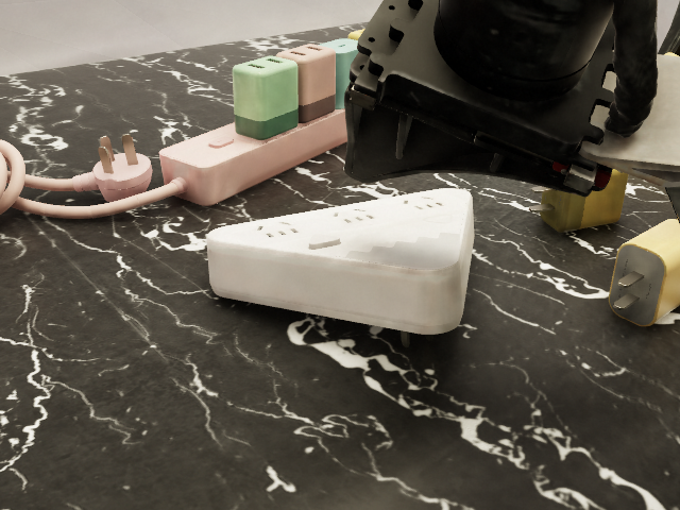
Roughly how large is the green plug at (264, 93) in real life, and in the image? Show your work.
Actual size ~ 5.5 cm
Endpoints: (264, 57), (266, 138)
Apparent size = sqrt((266 - 264)**2 + (138 - 57)**2) = 81 px
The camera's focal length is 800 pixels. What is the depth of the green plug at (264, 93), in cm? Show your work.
Distance from the camera = focal length * actual size / apparent size = 800 * 5.5 / 81 = 54.3 cm
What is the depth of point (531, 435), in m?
0.33
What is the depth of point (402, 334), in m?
0.38
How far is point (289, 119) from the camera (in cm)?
53.8
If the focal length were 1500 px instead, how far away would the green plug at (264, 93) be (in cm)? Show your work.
Distance from the camera = focal length * actual size / apparent size = 1500 * 5.5 / 81 = 101.9 cm
